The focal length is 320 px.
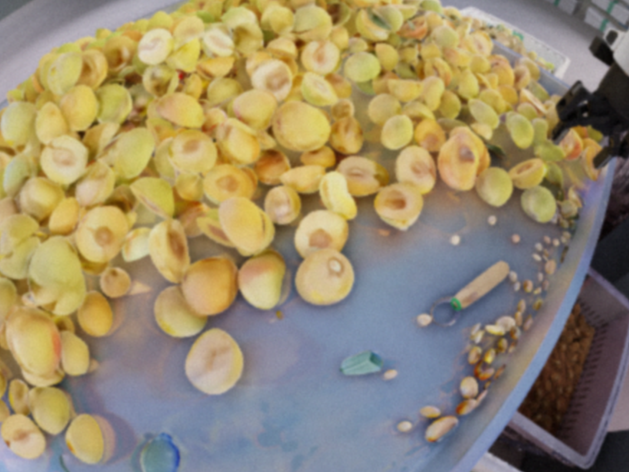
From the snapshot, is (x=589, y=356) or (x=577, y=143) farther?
(x=589, y=356)

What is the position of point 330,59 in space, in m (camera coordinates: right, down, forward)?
(0.024, -0.264, 0.437)

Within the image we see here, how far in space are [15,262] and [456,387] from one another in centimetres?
48.2

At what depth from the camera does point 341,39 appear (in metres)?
0.46

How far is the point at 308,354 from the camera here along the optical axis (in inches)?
12.42

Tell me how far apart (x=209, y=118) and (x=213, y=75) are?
0.07m

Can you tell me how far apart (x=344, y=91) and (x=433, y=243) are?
26.2 cm

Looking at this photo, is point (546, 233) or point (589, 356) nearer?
point (546, 233)

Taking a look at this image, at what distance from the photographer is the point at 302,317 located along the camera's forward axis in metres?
0.34

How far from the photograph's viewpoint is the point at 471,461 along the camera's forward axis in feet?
0.70

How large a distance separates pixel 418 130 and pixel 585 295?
0.52m

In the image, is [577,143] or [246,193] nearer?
[246,193]

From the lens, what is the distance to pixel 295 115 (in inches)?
14.87

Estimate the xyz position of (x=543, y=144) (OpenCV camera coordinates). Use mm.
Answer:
(382, -146, 431)

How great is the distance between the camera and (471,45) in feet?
1.78

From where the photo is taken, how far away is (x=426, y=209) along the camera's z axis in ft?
1.32

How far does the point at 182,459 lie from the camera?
0.26 meters

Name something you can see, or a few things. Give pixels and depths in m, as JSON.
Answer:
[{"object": "plastic crate", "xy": [589, 412], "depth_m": 0.387}]
